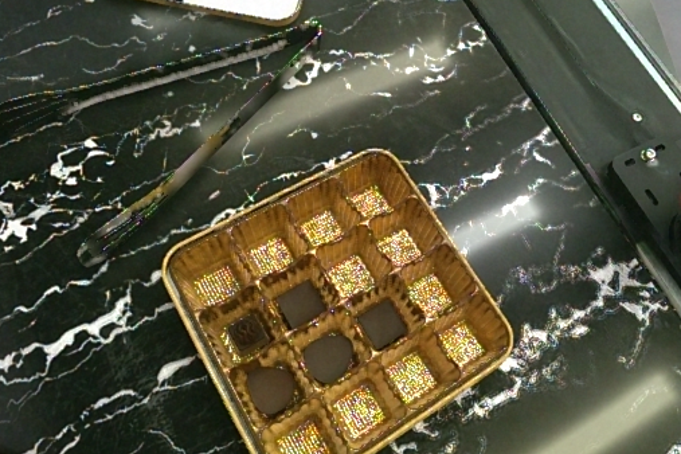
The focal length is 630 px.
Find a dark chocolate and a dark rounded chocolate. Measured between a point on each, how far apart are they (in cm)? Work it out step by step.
Dark chocolate: pixel (250, 329), depth: about 43.4 cm
Dark rounded chocolate: pixel (262, 382), depth: about 42.5 cm
Offset across the image: about 3.5 cm
Depth offset = 43.4 - 42.5 = 0.9 cm
Distance = sqrt(offset across the image^2 + depth offset^2) = sqrt(3.5^2 + 0.9^2) = 3.6 cm
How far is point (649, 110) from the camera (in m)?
0.597
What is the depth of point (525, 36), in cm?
61.7
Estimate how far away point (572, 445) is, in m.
0.463
